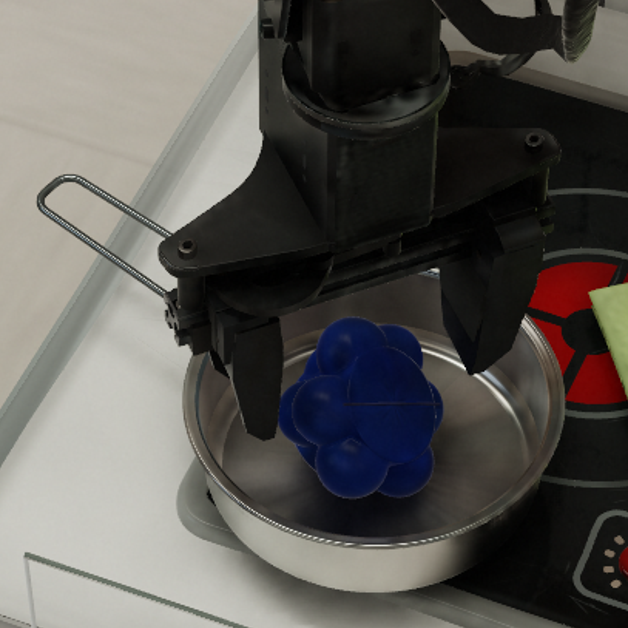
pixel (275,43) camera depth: 28 inches.
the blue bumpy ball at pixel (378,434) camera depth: 31 inches.
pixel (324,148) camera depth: 28 inches.
